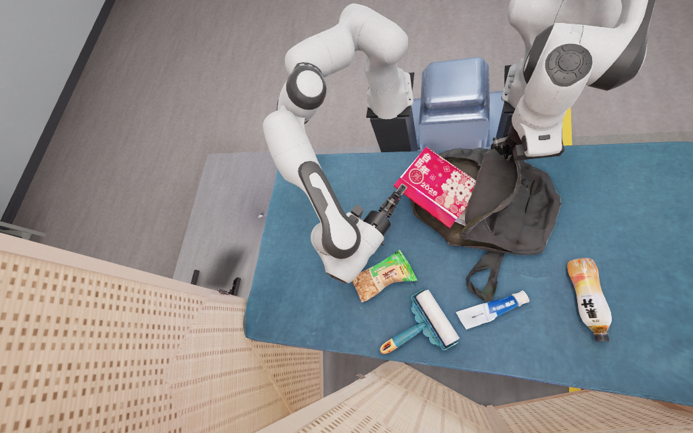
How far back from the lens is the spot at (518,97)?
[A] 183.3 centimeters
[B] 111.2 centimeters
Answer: B
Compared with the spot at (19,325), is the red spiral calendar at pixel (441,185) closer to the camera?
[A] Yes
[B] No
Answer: B
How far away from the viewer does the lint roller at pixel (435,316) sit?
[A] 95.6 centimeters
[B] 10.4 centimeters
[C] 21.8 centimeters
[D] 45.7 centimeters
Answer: A
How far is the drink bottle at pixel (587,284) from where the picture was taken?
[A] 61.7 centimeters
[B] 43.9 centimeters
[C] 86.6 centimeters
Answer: C
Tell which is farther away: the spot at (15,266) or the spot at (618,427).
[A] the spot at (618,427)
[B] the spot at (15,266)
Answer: A
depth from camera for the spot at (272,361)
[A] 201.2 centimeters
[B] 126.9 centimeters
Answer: B
